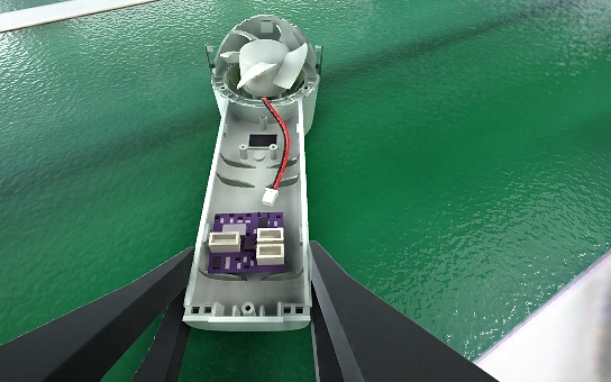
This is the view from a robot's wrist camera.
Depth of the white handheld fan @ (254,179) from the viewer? Approximately 0.147m.
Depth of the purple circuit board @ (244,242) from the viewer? Approximately 0.118m.
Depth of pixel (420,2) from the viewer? Approximately 0.332m.
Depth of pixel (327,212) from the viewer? Approximately 0.165m.
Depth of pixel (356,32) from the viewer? Approximately 0.289m.
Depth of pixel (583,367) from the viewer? Approximately 0.126m.
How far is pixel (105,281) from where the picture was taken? Its depth is about 0.136m.
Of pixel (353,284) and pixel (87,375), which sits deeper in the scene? Probably pixel (353,284).
